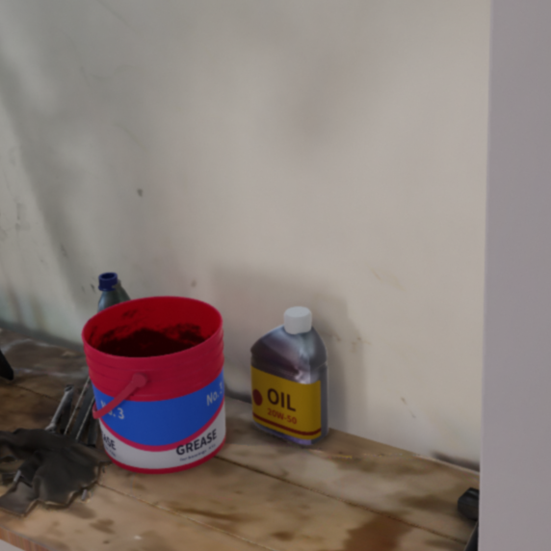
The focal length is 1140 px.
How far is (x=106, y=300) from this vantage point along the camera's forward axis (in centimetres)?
173.3

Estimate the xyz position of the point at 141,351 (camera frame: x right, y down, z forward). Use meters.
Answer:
(-0.205, 0.115, 1.719)

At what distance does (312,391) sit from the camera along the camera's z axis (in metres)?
1.609

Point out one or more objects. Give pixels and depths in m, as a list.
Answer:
- grease bucket [173,372]: 1.533 m
- oil jug [295,370]: 1.605 m

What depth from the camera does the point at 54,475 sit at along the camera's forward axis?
5.178 ft

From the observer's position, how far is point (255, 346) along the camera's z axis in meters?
1.644

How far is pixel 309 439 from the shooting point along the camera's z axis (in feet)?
5.383

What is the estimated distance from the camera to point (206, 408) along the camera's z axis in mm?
1591

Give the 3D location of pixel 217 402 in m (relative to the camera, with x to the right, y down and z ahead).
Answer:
(-0.084, 0.181, 1.612)

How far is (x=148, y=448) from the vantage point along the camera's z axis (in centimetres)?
158.0

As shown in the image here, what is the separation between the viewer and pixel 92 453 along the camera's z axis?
5.380 ft
